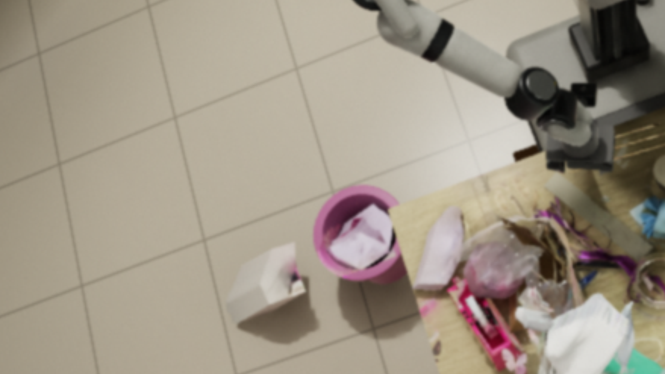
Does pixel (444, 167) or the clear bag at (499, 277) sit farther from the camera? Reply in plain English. Measured from the camera, the farther of pixel (444, 167) and the clear bag at (499, 277) is pixel (444, 167).
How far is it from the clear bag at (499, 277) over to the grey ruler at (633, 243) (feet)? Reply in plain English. Straight-line distance, the clear bag at (499, 277) to the grey ruler at (633, 243): 0.8ft.
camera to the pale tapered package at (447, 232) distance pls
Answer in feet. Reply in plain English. The photo places the pale tapered package at (447, 232) at a depth of 5.8ft.
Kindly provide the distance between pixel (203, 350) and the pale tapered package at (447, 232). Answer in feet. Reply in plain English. The vector from pixel (203, 350) to the pale tapered package at (447, 232) has a length of 3.7ft.
